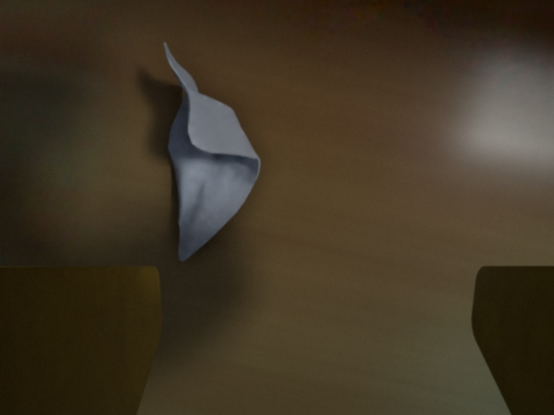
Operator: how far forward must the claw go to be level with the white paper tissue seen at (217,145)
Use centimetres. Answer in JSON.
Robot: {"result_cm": 7.2}
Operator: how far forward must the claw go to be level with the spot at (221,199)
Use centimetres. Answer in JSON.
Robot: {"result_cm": 9.5}
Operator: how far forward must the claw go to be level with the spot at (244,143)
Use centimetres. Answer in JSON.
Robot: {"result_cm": 8.3}
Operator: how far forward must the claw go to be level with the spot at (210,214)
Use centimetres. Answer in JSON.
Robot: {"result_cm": 9.2}
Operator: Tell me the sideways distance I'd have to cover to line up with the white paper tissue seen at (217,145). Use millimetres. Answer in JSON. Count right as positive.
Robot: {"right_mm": -28}
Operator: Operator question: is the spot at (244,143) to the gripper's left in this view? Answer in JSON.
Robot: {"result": true}
